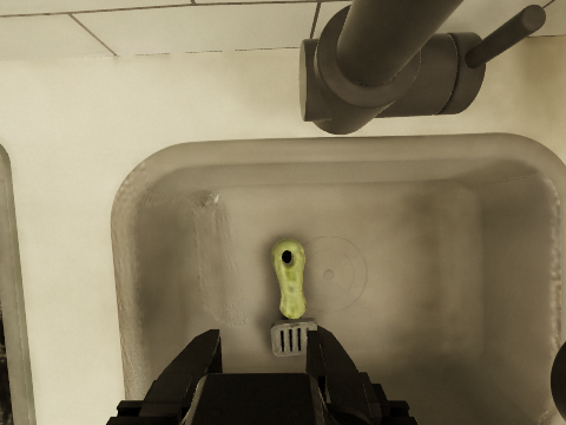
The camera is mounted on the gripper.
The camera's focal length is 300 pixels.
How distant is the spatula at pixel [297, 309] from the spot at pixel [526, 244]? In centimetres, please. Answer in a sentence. The segment joining the spot at pixel [526, 244] and the spatula at pixel [297, 309] has a length of 14.4 centimetres.
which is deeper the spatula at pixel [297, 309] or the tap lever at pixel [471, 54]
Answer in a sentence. For the spatula at pixel [297, 309] versus the tap lever at pixel [471, 54], the deeper object is the spatula.
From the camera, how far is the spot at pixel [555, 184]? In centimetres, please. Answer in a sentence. The estimated depth of the spot at pixel [555, 184] from the camera is 15.6 centimetres.
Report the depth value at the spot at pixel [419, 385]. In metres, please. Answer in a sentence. From the viewpoint of this photo, the spot at pixel [419, 385] is 0.208 metres away.
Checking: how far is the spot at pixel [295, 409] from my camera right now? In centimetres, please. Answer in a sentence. The spot at pixel [295, 409] is at a depth of 6.2 centimetres.
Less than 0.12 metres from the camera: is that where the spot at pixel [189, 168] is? No.
